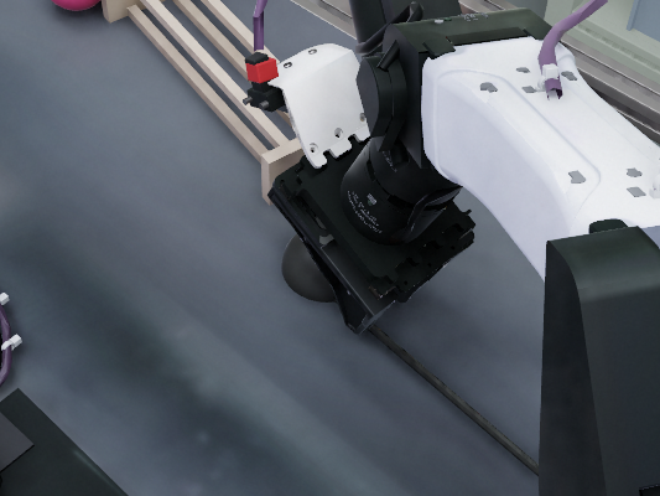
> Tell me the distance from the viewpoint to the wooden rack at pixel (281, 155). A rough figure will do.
0.83 meters.
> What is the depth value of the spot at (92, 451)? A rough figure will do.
0.73 meters.
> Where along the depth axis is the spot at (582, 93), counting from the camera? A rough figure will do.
0.47 meters.
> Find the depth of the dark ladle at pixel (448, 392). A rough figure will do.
0.76 meters.
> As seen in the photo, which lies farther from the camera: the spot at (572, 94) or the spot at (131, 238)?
The spot at (131, 238).
